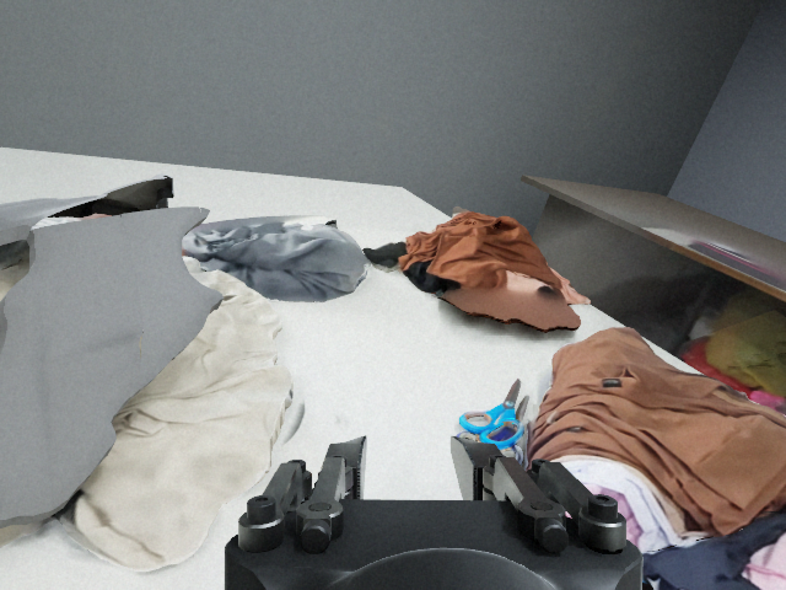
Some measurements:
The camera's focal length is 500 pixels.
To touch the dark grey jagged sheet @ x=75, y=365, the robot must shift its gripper 22.8 cm to the left, 1.7 cm up and 12.9 cm forward.
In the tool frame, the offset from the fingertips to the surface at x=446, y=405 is 6.7 cm to the right, 7.5 cm down and 40.6 cm forward.
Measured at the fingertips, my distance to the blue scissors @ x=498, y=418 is 40.4 cm.
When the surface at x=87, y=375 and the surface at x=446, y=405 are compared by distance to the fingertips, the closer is the surface at x=87, y=375.
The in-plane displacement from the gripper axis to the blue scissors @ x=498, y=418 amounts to 12.6 cm to the right and 8.4 cm down.
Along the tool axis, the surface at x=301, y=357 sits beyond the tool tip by 42.2 cm.
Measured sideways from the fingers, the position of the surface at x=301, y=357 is 11.8 cm to the left.
